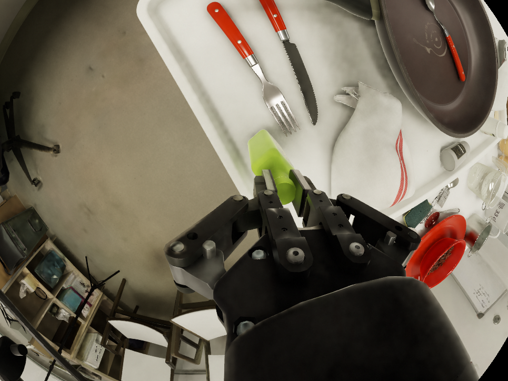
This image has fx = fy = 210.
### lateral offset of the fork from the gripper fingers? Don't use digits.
left by forty-eight millimetres

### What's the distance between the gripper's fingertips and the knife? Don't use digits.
one hundred eighty-six millimetres

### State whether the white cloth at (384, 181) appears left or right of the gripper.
right

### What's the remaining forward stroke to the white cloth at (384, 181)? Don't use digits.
fifty millimetres

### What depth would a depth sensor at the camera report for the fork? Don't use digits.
one hundred ninety-three millimetres

